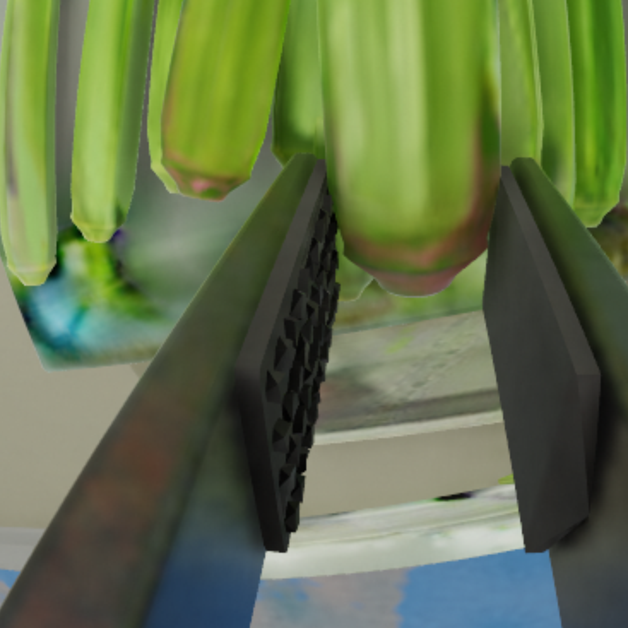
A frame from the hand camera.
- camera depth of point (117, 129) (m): 0.156
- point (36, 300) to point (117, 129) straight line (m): 0.081
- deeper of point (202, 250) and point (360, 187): point (202, 250)
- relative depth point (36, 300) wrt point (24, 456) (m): -0.207
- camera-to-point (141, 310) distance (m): 0.199
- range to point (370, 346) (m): 0.234
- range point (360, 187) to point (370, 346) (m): 0.160
